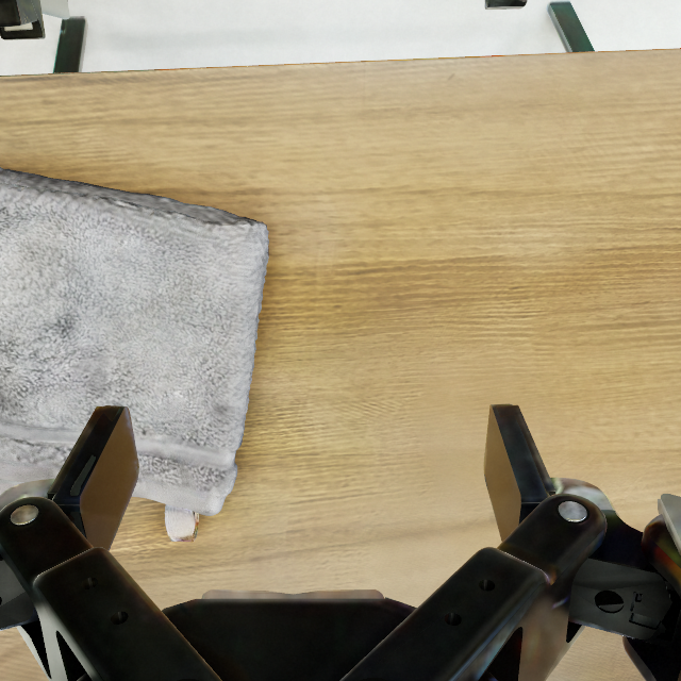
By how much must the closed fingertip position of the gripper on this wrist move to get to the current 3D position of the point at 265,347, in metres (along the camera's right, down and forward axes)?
(-0.035, -0.014, 0.238)

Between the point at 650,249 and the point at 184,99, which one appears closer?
the point at 184,99

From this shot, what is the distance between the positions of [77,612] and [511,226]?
357 millimetres

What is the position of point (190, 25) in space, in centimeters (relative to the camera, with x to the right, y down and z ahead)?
(-20.2, -42.7, 101.5)

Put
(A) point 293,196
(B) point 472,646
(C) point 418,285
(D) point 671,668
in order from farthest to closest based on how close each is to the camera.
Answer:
(C) point 418,285
(A) point 293,196
(D) point 671,668
(B) point 472,646

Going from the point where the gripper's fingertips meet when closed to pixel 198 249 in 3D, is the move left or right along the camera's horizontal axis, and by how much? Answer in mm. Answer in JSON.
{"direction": "left", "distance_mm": 64}

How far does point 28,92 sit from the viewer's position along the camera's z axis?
372mm

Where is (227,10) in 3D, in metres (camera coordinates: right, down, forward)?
(-0.153, -0.447, 1.014)

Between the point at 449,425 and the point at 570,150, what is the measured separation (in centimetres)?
17.6

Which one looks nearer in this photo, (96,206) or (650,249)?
(96,206)

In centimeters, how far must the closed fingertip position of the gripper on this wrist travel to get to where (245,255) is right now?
20.3

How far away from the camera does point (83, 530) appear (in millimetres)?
148

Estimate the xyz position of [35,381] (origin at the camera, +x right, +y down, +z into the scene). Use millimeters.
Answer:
(-159, 21, 390)

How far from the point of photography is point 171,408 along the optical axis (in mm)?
417

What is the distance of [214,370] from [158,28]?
30.10 inches

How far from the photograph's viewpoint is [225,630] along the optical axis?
116 mm

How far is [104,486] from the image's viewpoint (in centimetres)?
16.1

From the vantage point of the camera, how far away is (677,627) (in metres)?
0.13

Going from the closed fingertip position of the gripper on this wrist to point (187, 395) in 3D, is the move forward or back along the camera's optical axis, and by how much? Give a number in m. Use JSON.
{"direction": "forward", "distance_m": 0.219}

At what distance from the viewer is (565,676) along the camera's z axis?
1.800ft

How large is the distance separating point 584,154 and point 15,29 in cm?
31.2

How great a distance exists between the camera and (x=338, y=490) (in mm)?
472

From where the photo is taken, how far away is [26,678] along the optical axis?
495 millimetres

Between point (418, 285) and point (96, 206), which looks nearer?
point (96, 206)

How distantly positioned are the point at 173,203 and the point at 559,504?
0.997 ft

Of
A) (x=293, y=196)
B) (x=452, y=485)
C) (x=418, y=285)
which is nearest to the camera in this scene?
(x=293, y=196)

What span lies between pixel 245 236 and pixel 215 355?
7.0 centimetres
